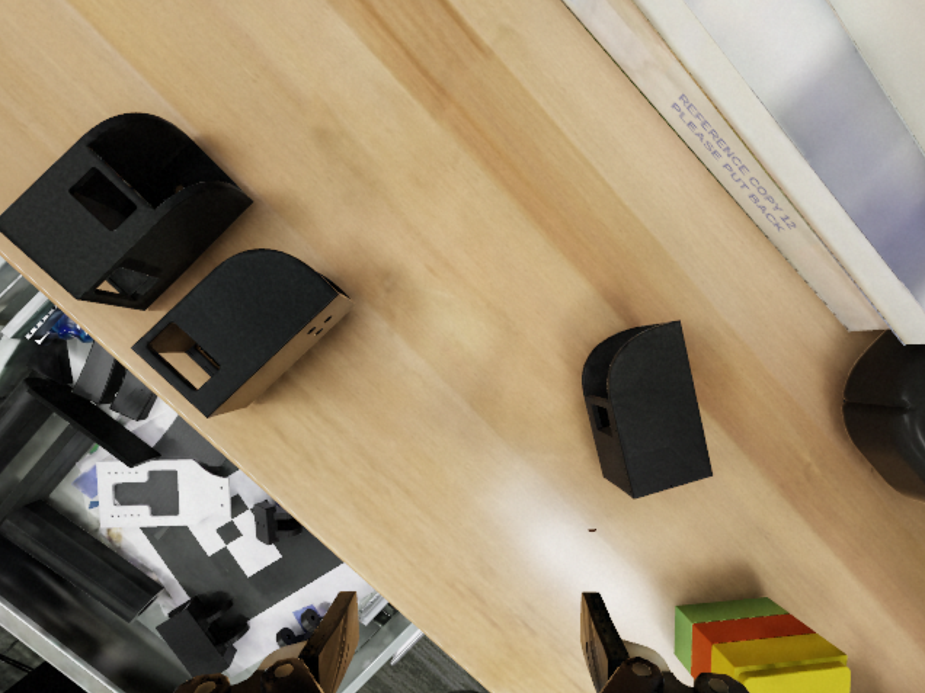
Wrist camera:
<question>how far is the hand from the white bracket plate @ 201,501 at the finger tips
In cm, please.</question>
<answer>40.7 cm</answer>
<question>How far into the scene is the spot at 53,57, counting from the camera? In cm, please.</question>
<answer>22.5 cm</answer>
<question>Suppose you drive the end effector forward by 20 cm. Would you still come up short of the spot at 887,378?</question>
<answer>no</answer>
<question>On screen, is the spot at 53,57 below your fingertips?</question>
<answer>no</answer>
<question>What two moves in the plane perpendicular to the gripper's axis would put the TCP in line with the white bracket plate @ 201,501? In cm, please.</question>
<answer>29.0 cm to the left; 6.8 cm down</answer>
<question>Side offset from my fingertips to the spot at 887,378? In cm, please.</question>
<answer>22.9 cm to the right</answer>
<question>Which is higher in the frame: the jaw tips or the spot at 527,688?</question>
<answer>the jaw tips</answer>
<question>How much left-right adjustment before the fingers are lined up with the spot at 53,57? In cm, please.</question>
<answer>20.9 cm to the left</answer>
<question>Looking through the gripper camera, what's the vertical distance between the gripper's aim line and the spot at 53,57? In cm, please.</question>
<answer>24.3 cm up</answer>
